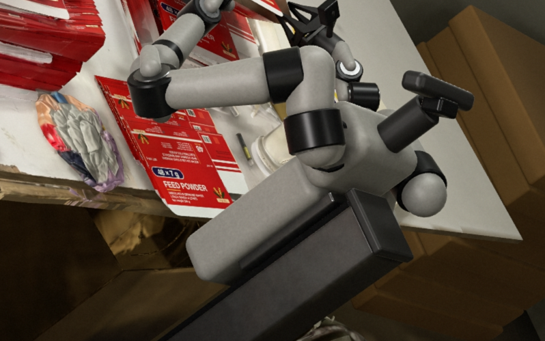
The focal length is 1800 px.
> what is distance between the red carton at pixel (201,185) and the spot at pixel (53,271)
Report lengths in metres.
0.60
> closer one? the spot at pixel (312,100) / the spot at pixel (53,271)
spot at pixel (312,100)
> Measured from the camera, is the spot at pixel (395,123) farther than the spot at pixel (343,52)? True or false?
false
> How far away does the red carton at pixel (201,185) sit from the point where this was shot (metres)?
3.39
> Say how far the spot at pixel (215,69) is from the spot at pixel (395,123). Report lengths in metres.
0.32
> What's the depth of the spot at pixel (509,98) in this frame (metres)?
5.45
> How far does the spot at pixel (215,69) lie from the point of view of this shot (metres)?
2.96
